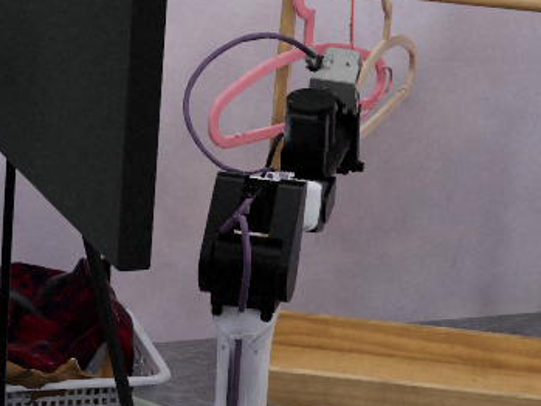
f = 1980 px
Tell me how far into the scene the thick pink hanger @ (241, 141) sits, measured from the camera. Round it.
2.5 meters
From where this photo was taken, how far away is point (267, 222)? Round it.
2.0 meters
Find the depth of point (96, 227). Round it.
1.2 meters
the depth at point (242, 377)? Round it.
2.0 meters
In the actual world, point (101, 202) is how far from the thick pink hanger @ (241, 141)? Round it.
1.3 meters
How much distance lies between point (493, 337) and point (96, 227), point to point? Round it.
1.7 meters
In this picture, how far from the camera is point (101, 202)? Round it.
1.2 meters
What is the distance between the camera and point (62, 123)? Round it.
1.3 meters
